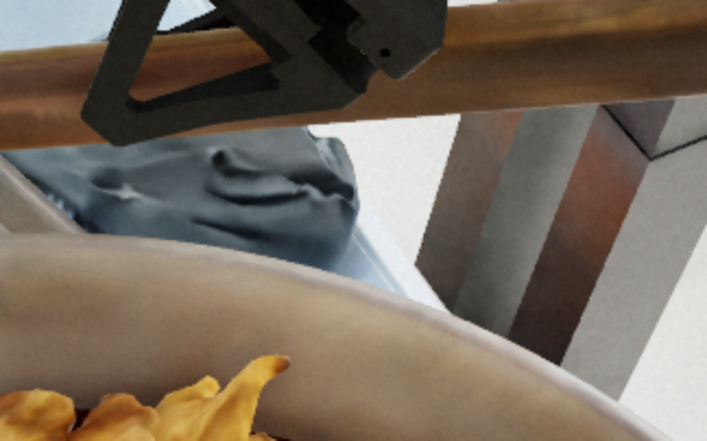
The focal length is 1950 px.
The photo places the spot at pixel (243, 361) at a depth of 26.2 inches.
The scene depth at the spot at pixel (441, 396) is 26.0 inches.
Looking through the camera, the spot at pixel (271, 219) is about 40.6 inches away.
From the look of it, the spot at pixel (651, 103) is 40.5 inches from the camera.
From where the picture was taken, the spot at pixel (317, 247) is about 40.8 inches away.
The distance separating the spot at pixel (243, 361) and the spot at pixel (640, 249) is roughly 19.5 inches.
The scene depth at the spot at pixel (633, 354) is 48.6 inches.
